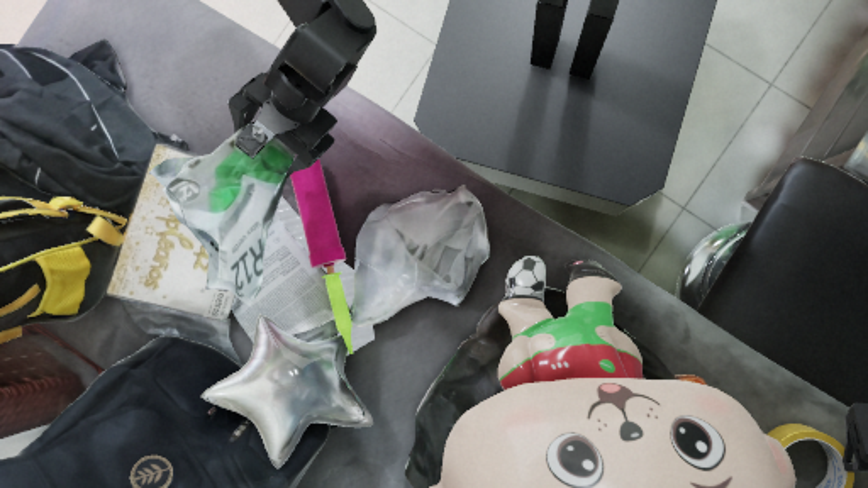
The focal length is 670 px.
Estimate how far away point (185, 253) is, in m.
0.978
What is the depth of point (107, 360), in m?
1.060
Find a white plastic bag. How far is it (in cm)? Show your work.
Position in the image: (422, 232)
Opposite edges: (354, 267), (488, 237)
Apparent span = sqrt((488 - 354)^2 + (267 - 237)^2) = 137 px
Physical span ≈ 19.8 cm
Distance = focal length * physical span / apparent span = 670 * 19.8 / 137 = 96.8 cm
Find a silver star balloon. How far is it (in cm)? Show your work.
Position in the image: (306, 393)
Opposite edges: (258, 430), (344, 340)
Apparent span = sqrt((344 - 258)^2 + (430 - 340)^2) = 124 px
Physical span ≈ 16.7 cm
Distance = focal length * physical span / apparent span = 670 * 16.7 / 124 = 90.2 cm
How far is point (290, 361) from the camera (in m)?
0.900
